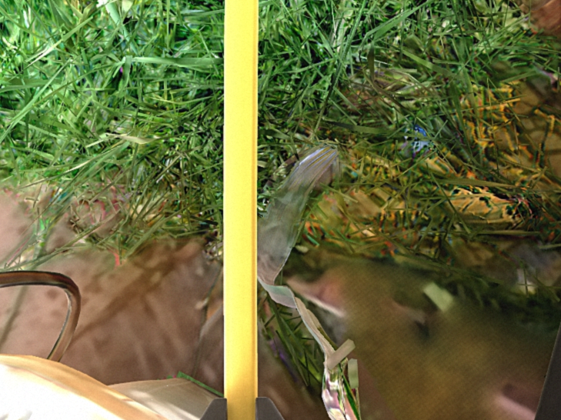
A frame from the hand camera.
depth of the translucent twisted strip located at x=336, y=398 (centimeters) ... 19.8
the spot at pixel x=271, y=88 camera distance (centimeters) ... 55.4
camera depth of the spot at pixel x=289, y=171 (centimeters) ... 52.5
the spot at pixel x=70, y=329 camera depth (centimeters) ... 23.5
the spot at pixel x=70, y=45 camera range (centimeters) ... 46.5
